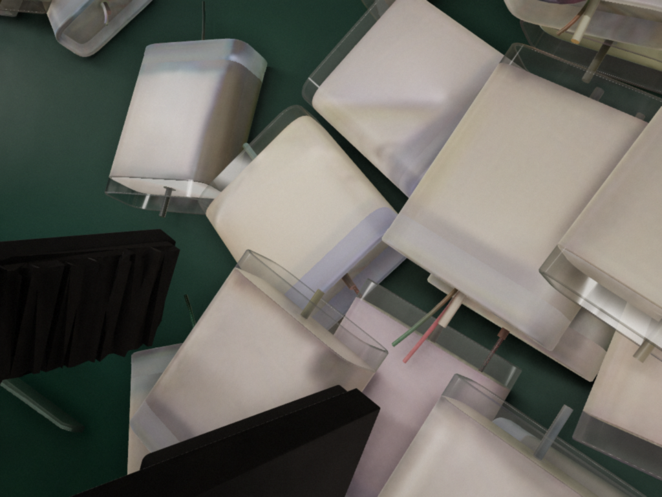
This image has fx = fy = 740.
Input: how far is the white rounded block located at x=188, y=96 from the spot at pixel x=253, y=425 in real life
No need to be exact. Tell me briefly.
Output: It's about 13 cm.
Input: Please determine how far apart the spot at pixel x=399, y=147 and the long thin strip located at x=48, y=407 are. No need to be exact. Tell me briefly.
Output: 14 cm
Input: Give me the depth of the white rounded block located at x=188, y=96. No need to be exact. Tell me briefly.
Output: Estimated at 22 cm.
